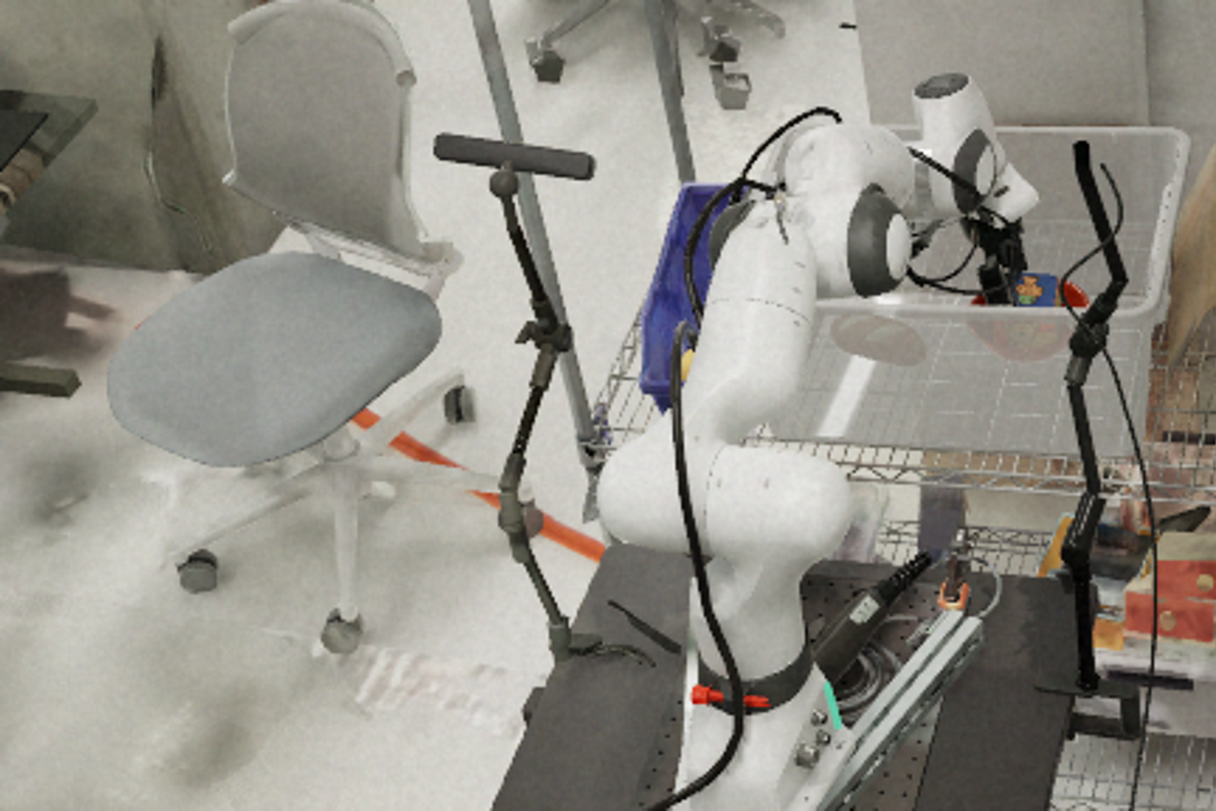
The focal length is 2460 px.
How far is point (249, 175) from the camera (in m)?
4.07
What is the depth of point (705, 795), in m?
2.51
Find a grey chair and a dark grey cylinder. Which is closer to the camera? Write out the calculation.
Grey chair: pixel (316, 128), depth ~ 395.5 cm
Dark grey cylinder: pixel (871, 612), depth ~ 274.7 cm
Comparison: 274.7 < 395.5
Closer to the camera: dark grey cylinder
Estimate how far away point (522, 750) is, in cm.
274.8
